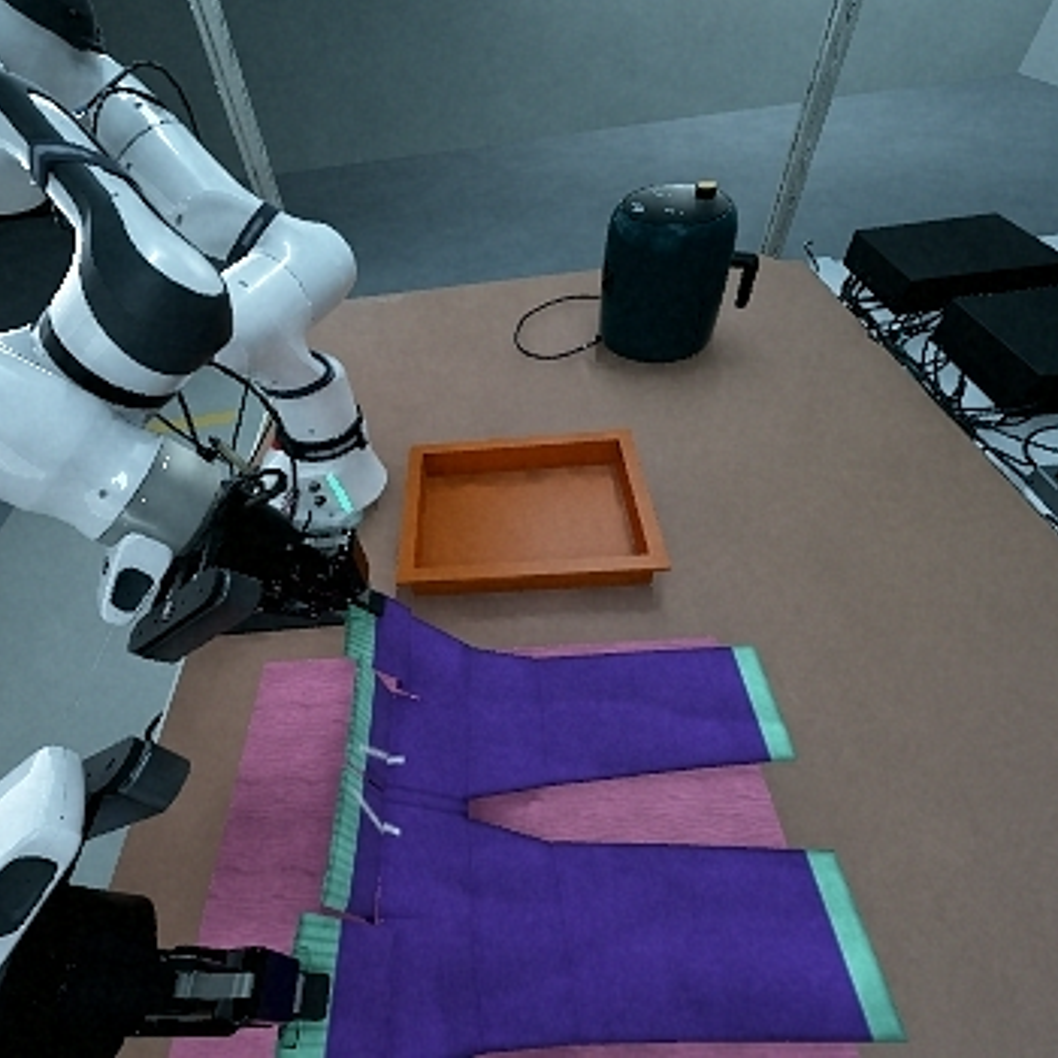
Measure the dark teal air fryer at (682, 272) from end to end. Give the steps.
Physical size: about 26.6 cm
Endpoints: (602, 272), (754, 272)
Apparent size = 754 - 602 = 152 px
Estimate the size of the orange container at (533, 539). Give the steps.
Physical size: about 36.0 cm
Endpoints: (402, 520), (652, 506)
Apparent size = sqrt((652 - 402)^2 + (520 - 506)^2) = 250 px
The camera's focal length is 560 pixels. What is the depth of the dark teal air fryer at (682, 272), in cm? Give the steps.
Distance from the camera = focal length * physical size / apparent size = 560 * 26.6 / 152 = 98.0 cm
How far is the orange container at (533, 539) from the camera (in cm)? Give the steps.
Distance from the camera = focal length * physical size / apparent size = 560 * 36.0 / 250 = 80.6 cm
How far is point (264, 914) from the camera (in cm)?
50.5
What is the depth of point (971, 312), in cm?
98.1
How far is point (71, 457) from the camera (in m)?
0.35
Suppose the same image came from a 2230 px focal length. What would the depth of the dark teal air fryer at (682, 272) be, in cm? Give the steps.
Distance from the camera = focal length * physical size / apparent size = 2230 * 26.6 / 152 = 390.2 cm
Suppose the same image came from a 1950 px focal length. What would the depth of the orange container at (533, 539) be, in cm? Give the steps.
Distance from the camera = focal length * physical size / apparent size = 1950 * 36.0 / 250 = 280.8 cm
